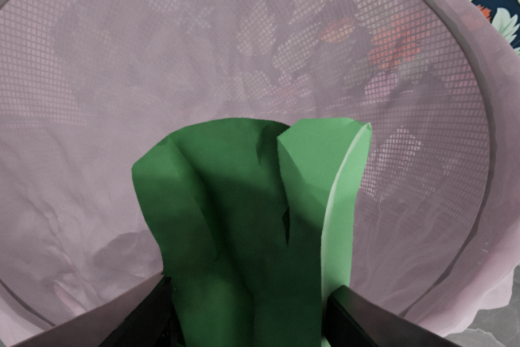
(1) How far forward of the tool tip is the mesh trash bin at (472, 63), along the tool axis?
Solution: Roughly 12.8cm.
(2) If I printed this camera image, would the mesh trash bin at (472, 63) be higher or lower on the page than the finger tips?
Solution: Higher.
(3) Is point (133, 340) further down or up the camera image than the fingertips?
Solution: Down.
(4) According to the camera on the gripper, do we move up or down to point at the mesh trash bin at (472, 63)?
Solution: Up.
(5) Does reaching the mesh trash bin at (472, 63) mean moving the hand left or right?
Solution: Right.
